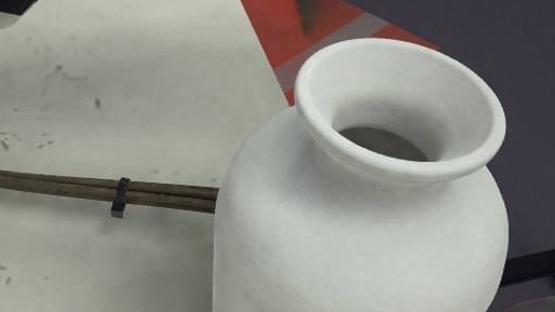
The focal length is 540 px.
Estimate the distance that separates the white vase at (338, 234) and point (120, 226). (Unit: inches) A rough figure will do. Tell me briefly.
Somewhere around 6 in.
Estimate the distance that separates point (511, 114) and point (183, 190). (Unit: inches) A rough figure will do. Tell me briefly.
Somewhere around 64 in.
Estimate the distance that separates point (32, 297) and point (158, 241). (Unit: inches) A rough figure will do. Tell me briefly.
Somewhere around 2 in.
